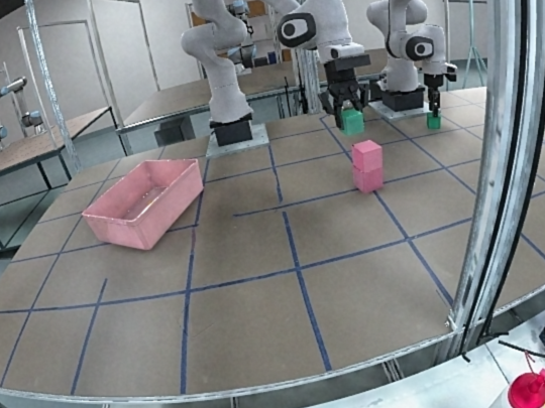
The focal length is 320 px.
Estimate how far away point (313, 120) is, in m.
1.407
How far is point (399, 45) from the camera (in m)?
1.019
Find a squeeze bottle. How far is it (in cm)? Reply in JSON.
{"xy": [522, 395], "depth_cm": 26.7}
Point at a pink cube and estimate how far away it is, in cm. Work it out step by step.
Pixel: (366, 150)
Edges: (363, 142), (371, 170)
Span in the image = √((371 - 363)² + (170 - 142)²) = 29 px
Real span ≈ 7.6 cm
Depth = focal length × real span / span in the image = 320 × 7.6 / 29 = 83.9 cm
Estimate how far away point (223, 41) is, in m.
1.082
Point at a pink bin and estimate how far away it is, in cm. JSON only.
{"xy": [131, 207], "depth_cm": 93.4}
